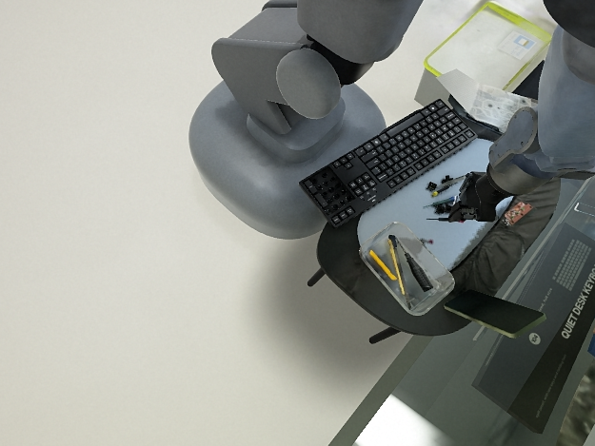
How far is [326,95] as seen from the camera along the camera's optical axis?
72.1 cm

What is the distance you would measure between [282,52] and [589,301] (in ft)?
2.669

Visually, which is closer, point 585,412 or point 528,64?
point 585,412

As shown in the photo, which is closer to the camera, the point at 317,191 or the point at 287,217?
the point at 317,191

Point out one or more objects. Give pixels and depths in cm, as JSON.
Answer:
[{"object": "clear plastic tub", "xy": [423, 304], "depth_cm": 76.0}, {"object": "phone", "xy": [487, 313], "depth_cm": 69.8}, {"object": "patterned membrane sheet", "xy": [503, 106], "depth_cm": 96.5}, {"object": "black keyboard", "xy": [335, 184], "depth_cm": 84.5}]

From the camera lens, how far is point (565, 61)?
0.286 meters

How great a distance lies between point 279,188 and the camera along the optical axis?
1036mm

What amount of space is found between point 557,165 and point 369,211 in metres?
0.394

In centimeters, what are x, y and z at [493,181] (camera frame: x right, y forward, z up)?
(29.0, 59.2, 6.4)

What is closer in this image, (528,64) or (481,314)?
(481,314)

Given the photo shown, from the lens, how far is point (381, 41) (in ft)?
2.102

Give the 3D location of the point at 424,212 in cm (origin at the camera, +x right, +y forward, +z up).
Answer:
(27.4, 85.6, 2.5)

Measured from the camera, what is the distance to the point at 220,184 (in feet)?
3.515

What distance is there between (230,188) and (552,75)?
2.714 feet

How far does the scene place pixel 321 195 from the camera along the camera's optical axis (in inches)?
32.89

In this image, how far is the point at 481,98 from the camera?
3.172ft

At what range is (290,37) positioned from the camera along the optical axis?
2.578 ft

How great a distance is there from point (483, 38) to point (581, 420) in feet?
4.045
